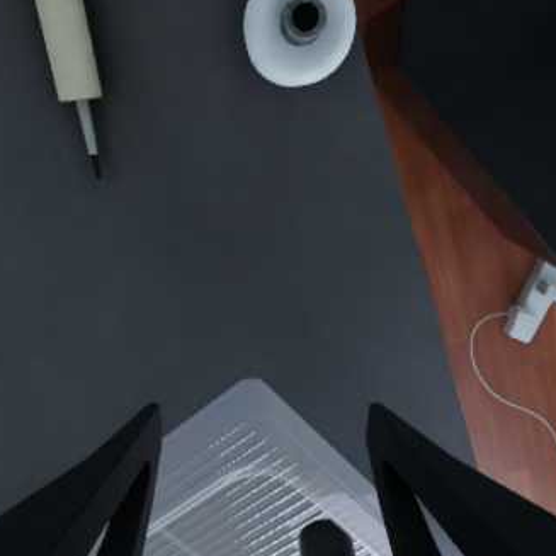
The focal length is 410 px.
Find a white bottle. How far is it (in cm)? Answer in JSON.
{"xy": [295, 39], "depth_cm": 11.9}
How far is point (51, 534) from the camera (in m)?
0.062
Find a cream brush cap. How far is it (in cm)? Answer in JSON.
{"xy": [56, 5], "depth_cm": 14.2}
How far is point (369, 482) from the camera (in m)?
0.236
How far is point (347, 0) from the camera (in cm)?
12.4
